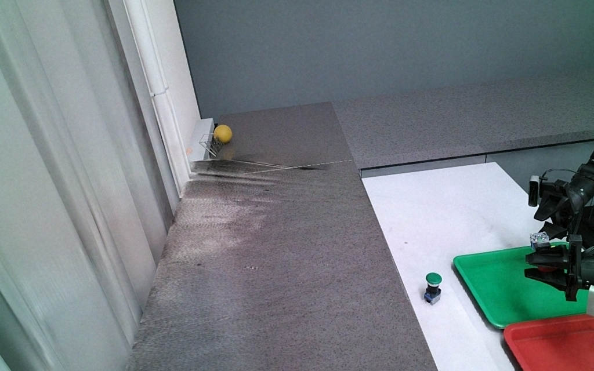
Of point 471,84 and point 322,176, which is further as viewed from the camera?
point 471,84

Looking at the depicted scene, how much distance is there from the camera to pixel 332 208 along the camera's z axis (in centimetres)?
128.2

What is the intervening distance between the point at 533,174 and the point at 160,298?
143.0cm

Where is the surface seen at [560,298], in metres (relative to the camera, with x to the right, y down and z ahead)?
(0.640, 0.274, 1.029)

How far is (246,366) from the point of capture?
85.1cm

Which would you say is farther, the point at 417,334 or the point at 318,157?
the point at 318,157

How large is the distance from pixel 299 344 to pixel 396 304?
9.21 inches

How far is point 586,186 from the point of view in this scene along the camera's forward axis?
0.960 metres

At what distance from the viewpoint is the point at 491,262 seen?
1154mm

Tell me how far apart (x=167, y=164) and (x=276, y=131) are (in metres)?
0.593

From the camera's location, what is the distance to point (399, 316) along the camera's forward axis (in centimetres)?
91.5

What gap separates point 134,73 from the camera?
3.848 ft

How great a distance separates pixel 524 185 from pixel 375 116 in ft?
2.134

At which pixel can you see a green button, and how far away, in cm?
(431, 280), 101.9 cm

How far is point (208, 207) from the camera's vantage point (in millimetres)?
1359

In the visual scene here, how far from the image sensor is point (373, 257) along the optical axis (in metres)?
1.081

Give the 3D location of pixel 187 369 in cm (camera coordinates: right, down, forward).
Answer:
(-22.3, 37.3, 85.9)

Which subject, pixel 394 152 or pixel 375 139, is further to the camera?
pixel 375 139
